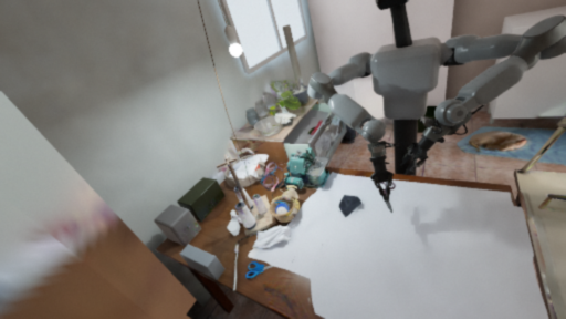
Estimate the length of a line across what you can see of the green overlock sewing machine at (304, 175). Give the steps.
True size ≈ 21.3 cm
Endpoints: (304, 152), (304, 188)
Size in pixels = 188 − 152 = 36 px
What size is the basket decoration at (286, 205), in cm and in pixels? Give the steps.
True size ≈ 16.7 cm
Endpoints: (275, 217), (297, 194)
Size in pixels = √((297 − 275)² + (217 − 194)²) = 32 px
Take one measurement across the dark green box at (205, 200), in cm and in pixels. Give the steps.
True size ≈ 18.8 cm
Endpoints: (192, 187), (213, 208)
Size in pixels = √((213 − 192)² + (208 − 187)²) = 30 px
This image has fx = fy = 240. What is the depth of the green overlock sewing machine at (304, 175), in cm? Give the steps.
Depth = focal length × true size ÷ size in pixels = 240 × 21.3 ÷ 36 = 142.0 cm
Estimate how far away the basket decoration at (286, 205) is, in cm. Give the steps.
Depth = focal length × true size ÷ size in pixels = 240 × 16.7 ÷ 32 = 125.2 cm
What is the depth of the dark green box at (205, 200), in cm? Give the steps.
Depth = focal length × true size ÷ size in pixels = 240 × 18.8 ÷ 30 = 150.4 cm
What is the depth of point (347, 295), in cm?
89.8
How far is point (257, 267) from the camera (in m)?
1.09
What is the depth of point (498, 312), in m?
0.74
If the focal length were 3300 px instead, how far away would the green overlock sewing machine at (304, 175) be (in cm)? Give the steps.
Depth = focal length × true size ÷ size in pixels = 3300 × 21.3 ÷ 36 = 1952.5 cm
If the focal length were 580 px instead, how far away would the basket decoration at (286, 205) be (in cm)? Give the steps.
Depth = focal length × true size ÷ size in pixels = 580 × 16.7 ÷ 32 = 302.7 cm
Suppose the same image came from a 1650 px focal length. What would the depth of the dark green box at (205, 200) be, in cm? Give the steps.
Depth = focal length × true size ÷ size in pixels = 1650 × 18.8 ÷ 30 = 1034.0 cm
